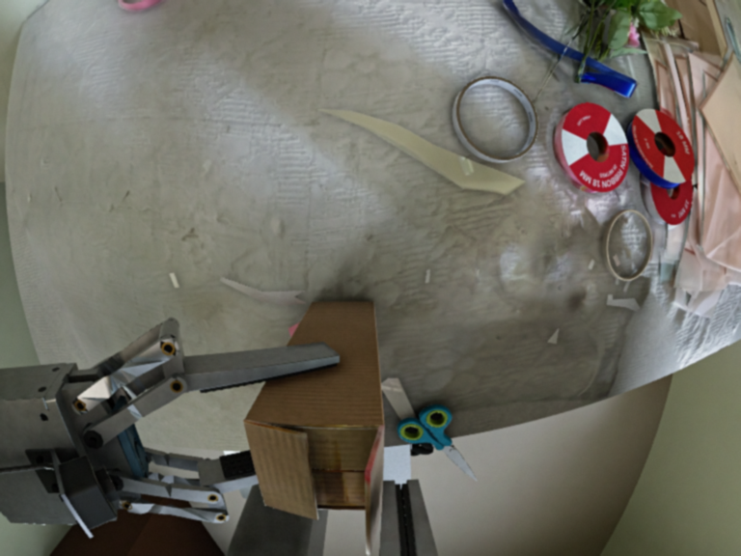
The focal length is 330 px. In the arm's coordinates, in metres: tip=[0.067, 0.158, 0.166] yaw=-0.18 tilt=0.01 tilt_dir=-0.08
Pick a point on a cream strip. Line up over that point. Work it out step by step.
Cream strip: at (457, 167)
Where the gripper would land: (381, 330)
Error right in the picture ≈ 0.068 m
Error up in the picture ≈ 0.151 m
Picture right, in the arm's axes = (cos(yaw), sin(yaw)) = (cos(-0.18), sin(-0.18)) = (0.984, -0.179)
Picture up, in the arm's axes = (-sin(yaw), cos(yaw)) = (0.179, 0.984)
Move = error right × picture right + error up × picture up = 0.068 × (0.984, -0.179) + 0.151 × (0.179, 0.984) = (0.094, 0.136) m
New position = tip + move = (0.067, 0.158) + (0.094, 0.136) = (0.161, 0.294) m
Length of the move = √(0.094² + 0.136²) = 0.165 m
Lined up already (within 0.02 m)? 0.165 ≥ 0.02, so no
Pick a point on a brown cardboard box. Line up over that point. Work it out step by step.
Brown cardboard box: at (312, 413)
Where the gripper would land: (381, 330)
Error right in the picture ≈ -0.036 m
Error up in the picture ≈ 0.028 m, after correcting for the viewing angle (in raw pixels, the point is below the landing spot)
Picture right, in the arm's axes = (cos(yaw), sin(yaw)) = (cos(-0.18), sin(-0.18)) = (0.984, -0.179)
Picture up, in the arm's axes = (-sin(yaw), cos(yaw)) = (0.179, 0.984)
Move = error right × picture right + error up × picture up = -0.036 × (0.984, -0.179) + 0.028 × (0.179, 0.984) = (-0.030, 0.034) m
New position = tip + move = (0.067, 0.158) + (-0.030, 0.034) = (0.037, 0.192) m
Length of the move = √((-0.030)² + 0.034²) = 0.045 m
Lined up already (within 0.02 m)? 0.045 ≥ 0.02, so no
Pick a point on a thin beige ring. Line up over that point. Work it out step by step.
Thin beige ring: at (644, 221)
Where the gripper would land: (381, 330)
Error right in the picture ≈ 0.302 m
Error up in the picture ≈ 0.115 m
Picture right, in the arm's axes = (cos(yaw), sin(yaw)) = (cos(-0.18), sin(-0.18)) = (0.984, -0.179)
Picture up, in the arm's axes = (-sin(yaw), cos(yaw)) = (0.179, 0.984)
Move = error right × picture right + error up × picture up = 0.302 × (0.984, -0.179) + 0.115 × (0.179, 0.984) = (0.318, 0.059) m
New position = tip + move = (0.067, 0.158) + (0.318, 0.059) = (0.385, 0.217) m
Length of the move = √(0.318² + 0.059²) = 0.323 m
Lined up already (within 0.02 m)? 0.323 ≥ 0.02, so no
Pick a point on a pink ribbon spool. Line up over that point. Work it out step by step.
Pink ribbon spool: at (567, 130)
Where the gripper would land: (381, 330)
Error right in the picture ≈ 0.177 m
Error up in the picture ≈ 0.195 m
Picture right, in the arm's axes = (cos(yaw), sin(yaw)) = (cos(-0.18), sin(-0.18)) = (0.984, -0.179)
Picture up, in the arm's axes = (-sin(yaw), cos(yaw)) = (0.179, 0.984)
Move = error right × picture right + error up × picture up = 0.177 × (0.984, -0.179) + 0.195 × (0.179, 0.984) = (0.209, 0.160) m
New position = tip + move = (0.067, 0.158) + (0.209, 0.160) = (0.276, 0.318) m
Length of the move = √(0.209² + 0.160²) = 0.263 m
Lined up already (within 0.02 m)? 0.263 ≥ 0.02, so no
